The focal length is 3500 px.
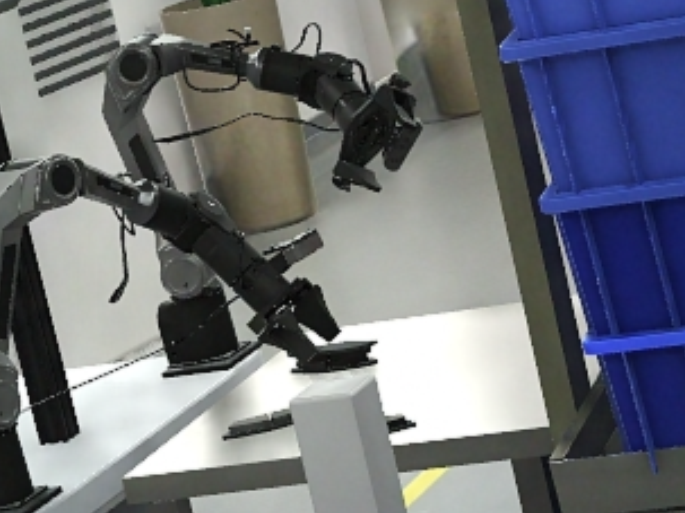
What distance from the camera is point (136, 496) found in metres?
4.06

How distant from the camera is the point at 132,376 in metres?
4.72

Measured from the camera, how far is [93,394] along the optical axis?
466.8cm

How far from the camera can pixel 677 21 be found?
11.260 feet

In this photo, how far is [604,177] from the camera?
11.617 ft

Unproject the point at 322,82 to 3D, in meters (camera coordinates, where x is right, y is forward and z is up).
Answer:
(-0.026, 4.536, 0.226)

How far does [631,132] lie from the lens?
11.516ft

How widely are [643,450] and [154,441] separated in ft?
2.99

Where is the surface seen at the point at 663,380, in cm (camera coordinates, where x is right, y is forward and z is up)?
(33.2, 361.8, -12.9)

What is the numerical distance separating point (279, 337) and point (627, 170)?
90.2 centimetres

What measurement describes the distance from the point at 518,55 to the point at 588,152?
0.13m

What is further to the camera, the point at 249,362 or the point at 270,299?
the point at 249,362

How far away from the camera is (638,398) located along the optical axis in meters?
3.63

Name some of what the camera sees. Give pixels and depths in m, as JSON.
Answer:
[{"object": "blue crate", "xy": [611, 236], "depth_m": 3.565}]

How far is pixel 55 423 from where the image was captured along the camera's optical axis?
4.43m

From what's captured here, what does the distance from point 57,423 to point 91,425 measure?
0.07 m

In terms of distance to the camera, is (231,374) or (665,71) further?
(231,374)

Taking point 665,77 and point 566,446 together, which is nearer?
point 665,77
